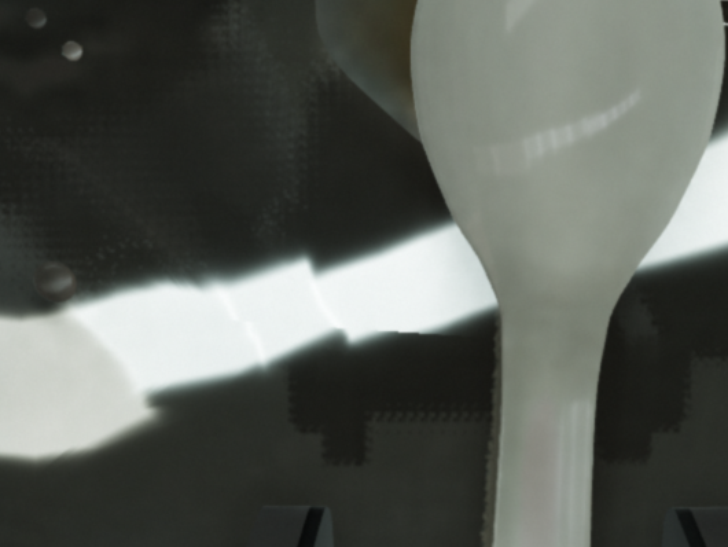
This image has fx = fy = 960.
Tell me the depth offset from pixel (x=458, y=96) to pixel (x=44, y=366). Use meters. No need to be exact.
Answer:
0.03 m
Looking at this photo, is the white spoon @ (x=530, y=90) or pixel (x=650, y=371) farther from where the picture was taken?
Answer:
pixel (x=650, y=371)
pixel (x=566, y=202) or pixel (x=463, y=421) nearer to camera
Answer:
pixel (x=566, y=202)
Along the viewing direction, how far away is pixel (x=323, y=268)? Use meters. No need to be exact.
Answer:
0.12 m
